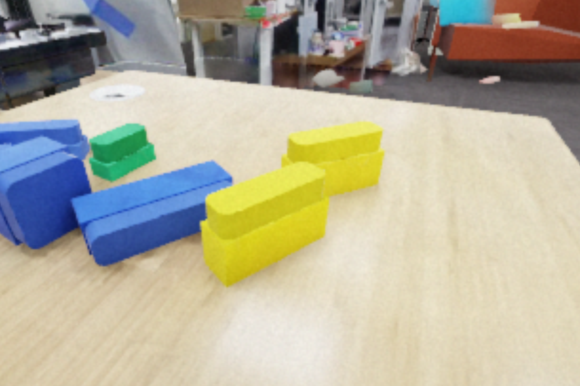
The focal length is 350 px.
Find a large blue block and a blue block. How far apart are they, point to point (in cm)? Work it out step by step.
Large blue block: at (122, 221), depth ≈ 25.8 cm
Blue block: at (37, 215), depth ≈ 26.5 cm
Difference in the image plane ≈ 6.7 cm
Depth difference = 26.5 - 25.8 = 0.7 cm
Distance = √(difference in the image plane² + depth difference²) = √(6.7² + 0.7²) = 6.7 cm
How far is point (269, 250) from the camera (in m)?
0.251
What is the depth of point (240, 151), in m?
0.425
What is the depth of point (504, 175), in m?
0.370
